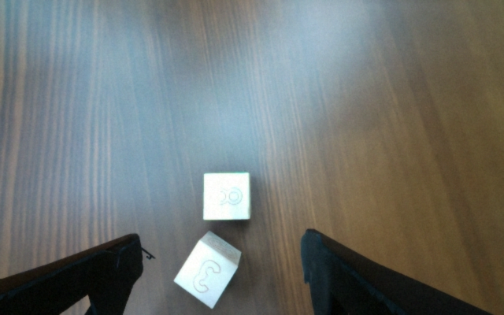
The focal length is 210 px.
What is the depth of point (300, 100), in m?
0.173
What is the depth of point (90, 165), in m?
0.172
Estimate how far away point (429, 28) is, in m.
0.177
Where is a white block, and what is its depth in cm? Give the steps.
Pixel: (229, 198)
Opposite edges: (204, 196), (251, 196)
Size in the image = 251 - 204 = 47 px
Physical size ≈ 3.1 cm
Distance from the camera = focal length * physical size / size in the image = 210 * 3.1 / 47 = 13.9 cm
